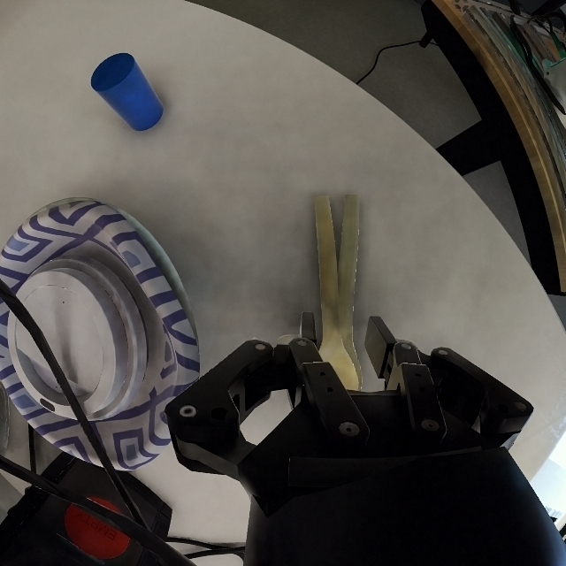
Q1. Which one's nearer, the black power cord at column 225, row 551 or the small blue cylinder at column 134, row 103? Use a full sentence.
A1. The black power cord at column 225, row 551 and the small blue cylinder at column 134, row 103 differ in depth, and the closer of them is the small blue cylinder.

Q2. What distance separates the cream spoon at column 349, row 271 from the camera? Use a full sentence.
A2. The estimated depth of the cream spoon at column 349, row 271 from the camera is 17.6cm.

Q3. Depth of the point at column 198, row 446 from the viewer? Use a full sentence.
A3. The scene depth at the point at column 198, row 446 is 7.3cm.

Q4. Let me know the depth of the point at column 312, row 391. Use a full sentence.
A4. From where the picture was taken, the point at column 312, row 391 is about 8.5cm away.

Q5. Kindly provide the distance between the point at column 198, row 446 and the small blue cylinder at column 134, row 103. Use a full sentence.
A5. The Euclidean distance from the point at column 198, row 446 to the small blue cylinder at column 134, row 103 measures 18.3cm.

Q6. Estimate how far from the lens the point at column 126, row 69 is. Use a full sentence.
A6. By my estimate, the point at column 126, row 69 is 10.7cm from the camera.

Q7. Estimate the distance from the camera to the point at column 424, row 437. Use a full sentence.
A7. The depth of the point at column 424, row 437 is 6.4cm.

